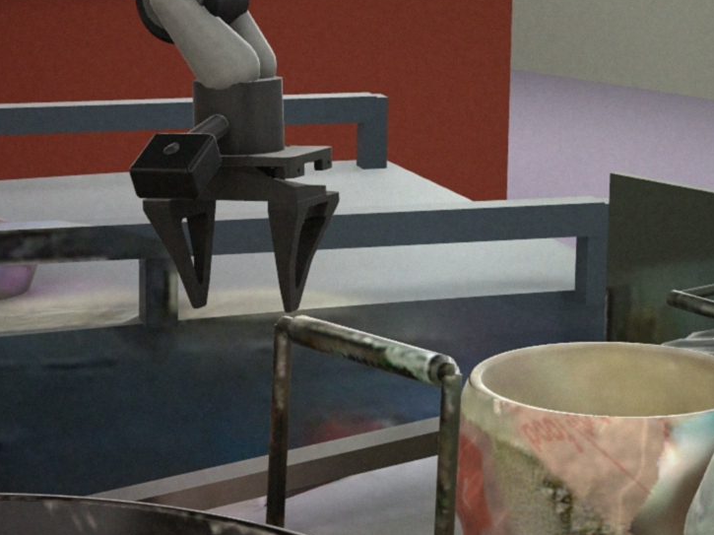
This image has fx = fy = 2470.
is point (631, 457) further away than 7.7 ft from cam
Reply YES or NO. NO
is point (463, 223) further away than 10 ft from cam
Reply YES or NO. NO
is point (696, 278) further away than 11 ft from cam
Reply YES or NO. NO
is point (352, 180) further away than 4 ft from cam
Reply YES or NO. YES
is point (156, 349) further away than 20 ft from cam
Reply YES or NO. NO
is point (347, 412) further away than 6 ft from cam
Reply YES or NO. YES
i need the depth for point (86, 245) approximately 7.2 ft
